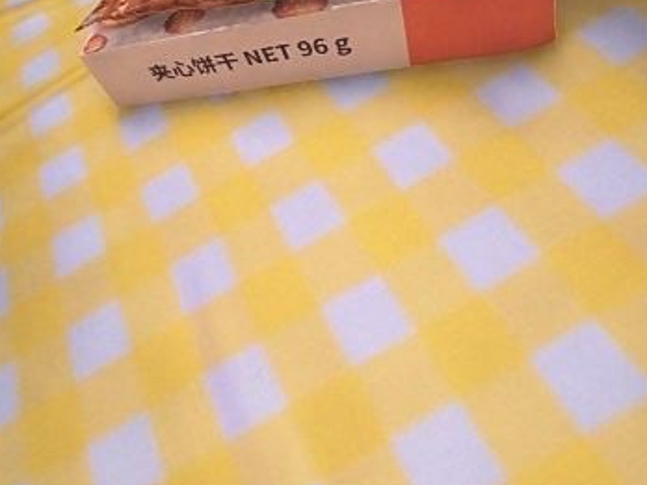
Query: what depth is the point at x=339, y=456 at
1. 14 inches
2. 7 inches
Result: 2
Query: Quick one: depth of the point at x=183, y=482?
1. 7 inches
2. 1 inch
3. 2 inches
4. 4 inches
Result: 1
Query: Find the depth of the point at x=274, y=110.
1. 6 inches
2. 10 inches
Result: 2
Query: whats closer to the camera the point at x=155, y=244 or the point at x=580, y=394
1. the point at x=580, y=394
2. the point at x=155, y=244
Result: 1
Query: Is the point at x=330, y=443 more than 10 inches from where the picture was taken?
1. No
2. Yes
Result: 1
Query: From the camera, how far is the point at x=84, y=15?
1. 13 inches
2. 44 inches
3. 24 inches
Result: 1
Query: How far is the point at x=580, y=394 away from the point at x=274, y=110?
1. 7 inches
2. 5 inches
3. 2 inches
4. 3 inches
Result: 1
